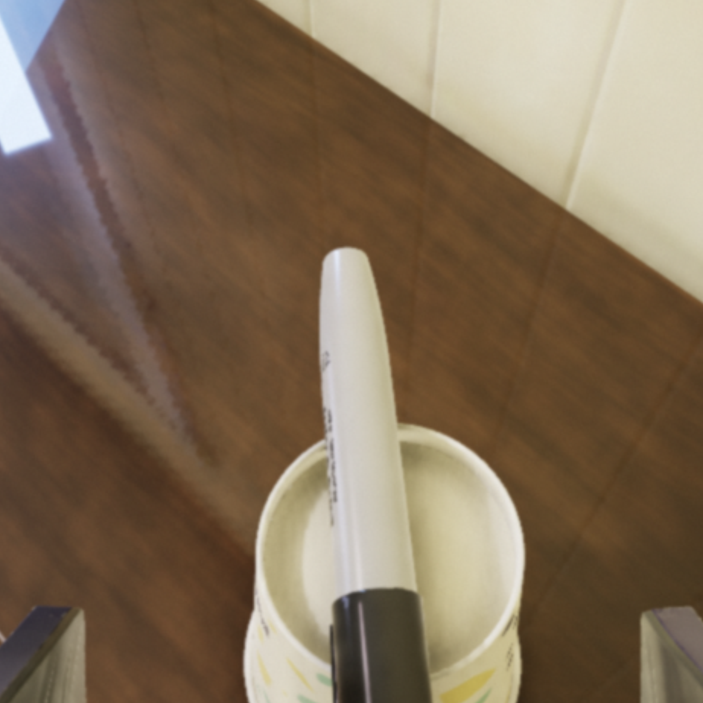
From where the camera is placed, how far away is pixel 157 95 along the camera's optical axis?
0.43 m

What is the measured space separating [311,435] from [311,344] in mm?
38

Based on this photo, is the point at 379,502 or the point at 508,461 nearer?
the point at 379,502

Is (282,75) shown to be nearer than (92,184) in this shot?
No

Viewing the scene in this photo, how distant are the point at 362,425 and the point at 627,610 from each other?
15.5cm

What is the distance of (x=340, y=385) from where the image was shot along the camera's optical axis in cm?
21.3

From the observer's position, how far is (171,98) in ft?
1.40

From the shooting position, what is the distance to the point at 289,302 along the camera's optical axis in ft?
1.23

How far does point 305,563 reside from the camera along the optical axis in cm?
21.8

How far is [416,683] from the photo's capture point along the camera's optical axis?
181 millimetres

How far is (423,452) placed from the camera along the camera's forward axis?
231 mm

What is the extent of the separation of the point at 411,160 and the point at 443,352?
0.10 meters

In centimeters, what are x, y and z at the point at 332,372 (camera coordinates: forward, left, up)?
(21.6, 0.4, -0.5)

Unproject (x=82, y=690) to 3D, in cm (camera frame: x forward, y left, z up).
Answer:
(14.9, 4.1, -5.2)

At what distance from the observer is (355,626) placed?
0.19 metres

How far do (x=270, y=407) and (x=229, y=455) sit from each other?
24 mm

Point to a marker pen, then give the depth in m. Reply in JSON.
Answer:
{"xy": [365, 531], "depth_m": 0.195}

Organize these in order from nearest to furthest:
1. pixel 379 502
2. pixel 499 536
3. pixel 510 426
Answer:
pixel 379 502 < pixel 499 536 < pixel 510 426
